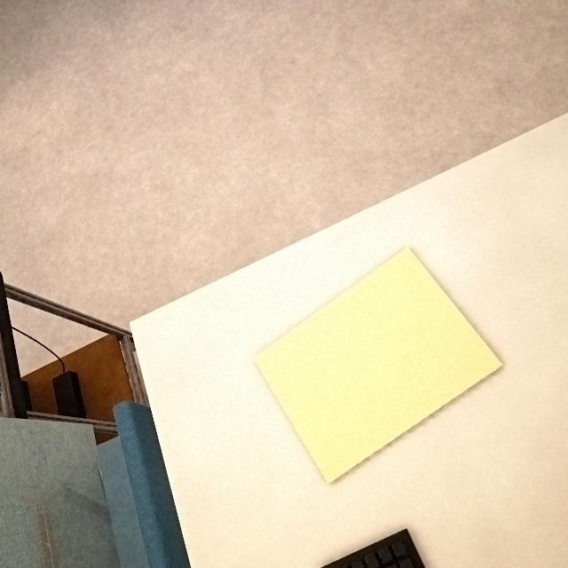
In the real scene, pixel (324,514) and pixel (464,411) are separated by 0.23 m, point to point.
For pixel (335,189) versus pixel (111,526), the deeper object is pixel (335,189).
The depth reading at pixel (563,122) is 0.85 m.
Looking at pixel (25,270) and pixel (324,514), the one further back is pixel (25,270).
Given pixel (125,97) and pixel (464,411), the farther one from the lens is pixel (125,97).
